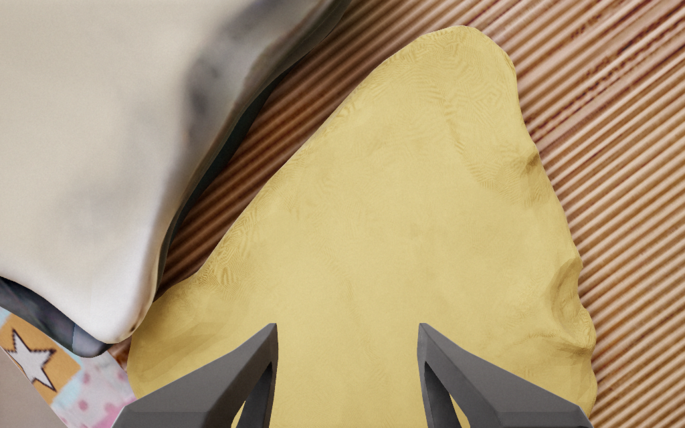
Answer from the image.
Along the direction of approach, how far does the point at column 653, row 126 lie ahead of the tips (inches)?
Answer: 6.0in
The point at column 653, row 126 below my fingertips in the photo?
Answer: No
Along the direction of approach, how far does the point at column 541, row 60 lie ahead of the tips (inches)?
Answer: 6.5in
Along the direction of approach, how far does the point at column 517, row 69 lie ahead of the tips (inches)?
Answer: 6.4in
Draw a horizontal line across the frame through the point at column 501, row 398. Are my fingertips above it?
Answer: Yes
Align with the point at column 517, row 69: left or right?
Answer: Right
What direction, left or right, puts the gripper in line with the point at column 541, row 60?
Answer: Right
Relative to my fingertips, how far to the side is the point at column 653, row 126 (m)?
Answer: Right 0.195m
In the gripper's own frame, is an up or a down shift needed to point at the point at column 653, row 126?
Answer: Up
